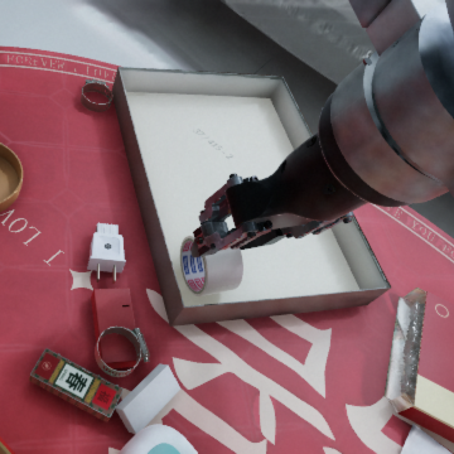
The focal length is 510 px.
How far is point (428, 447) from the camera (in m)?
0.426
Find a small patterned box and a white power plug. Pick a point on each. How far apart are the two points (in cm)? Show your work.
Small patterned box: at (88, 392), depth ~ 37.3 cm
White power plug: at (102, 252), depth ~ 43.6 cm
Difference in the image plane ~ 10.0 cm
Depth difference = 43.6 - 37.3 = 6.3 cm
Distance = sqrt(difference in the image plane**2 + depth difference**2) = sqrt(10.0**2 + 6.3**2) = 11.8 cm
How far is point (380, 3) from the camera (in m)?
0.228
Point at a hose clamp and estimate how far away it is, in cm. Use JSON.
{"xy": [98, 86], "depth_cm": 56.8}
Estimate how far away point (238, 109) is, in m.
0.619
